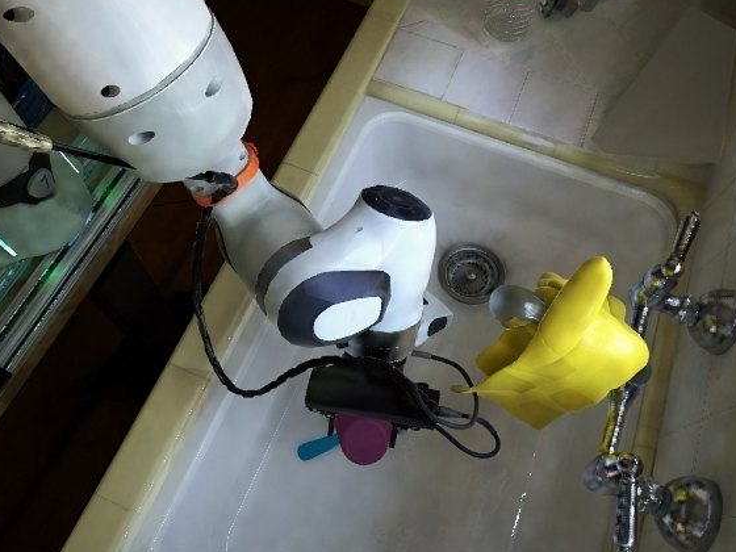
viewer distance to the sink drain strainer @ (468, 279) = 39.3 inches.
Distance (the faucet handle @ (627, 535), point (560, 1)) = 31.6 inches.
the water bottle @ (501, 9) depth beyond the yellow gloves @ (577, 363) = 14.1 inches.
point (589, 519) z-depth = 28.4 inches.
range to the faucet handle @ (627, 535) = 18.3 inches.
